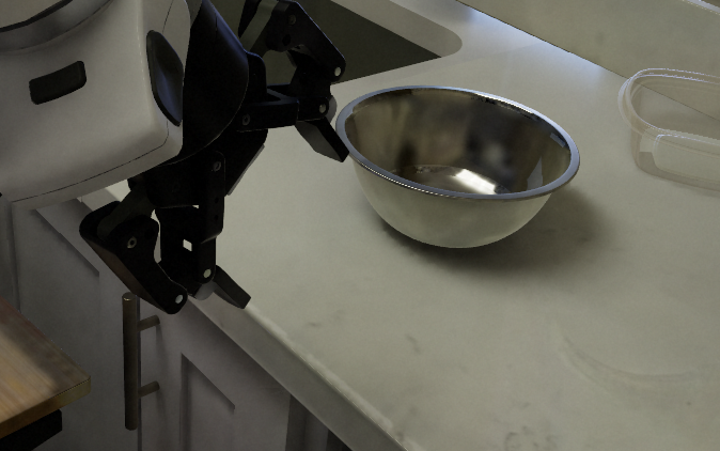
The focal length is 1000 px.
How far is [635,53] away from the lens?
45.59 inches

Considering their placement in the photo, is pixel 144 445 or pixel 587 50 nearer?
pixel 144 445

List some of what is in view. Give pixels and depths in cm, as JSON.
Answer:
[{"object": "silver bowl", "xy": [433, 172], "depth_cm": 90.8}]

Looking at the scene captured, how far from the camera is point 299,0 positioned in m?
1.447

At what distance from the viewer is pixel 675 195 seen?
944 millimetres

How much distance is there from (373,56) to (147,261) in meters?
0.973

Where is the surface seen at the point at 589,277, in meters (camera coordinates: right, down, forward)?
(0.184, 0.042, 0.808)

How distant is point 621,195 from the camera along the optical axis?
0.933 m

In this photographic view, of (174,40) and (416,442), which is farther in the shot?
(416,442)

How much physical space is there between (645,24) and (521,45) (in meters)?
0.157

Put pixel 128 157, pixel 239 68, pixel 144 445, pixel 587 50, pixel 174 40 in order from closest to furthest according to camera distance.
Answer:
pixel 128 157, pixel 174 40, pixel 239 68, pixel 144 445, pixel 587 50

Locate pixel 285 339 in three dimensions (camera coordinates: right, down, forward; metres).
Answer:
(-0.052, 0.079, 0.699)

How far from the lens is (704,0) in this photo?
109.9 centimetres

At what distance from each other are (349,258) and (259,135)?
0.333 metres

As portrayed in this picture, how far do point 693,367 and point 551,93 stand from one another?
466mm

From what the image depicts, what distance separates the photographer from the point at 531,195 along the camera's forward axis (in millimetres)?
752

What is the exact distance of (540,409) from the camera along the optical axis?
666 mm

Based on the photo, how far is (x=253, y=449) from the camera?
0.817 meters
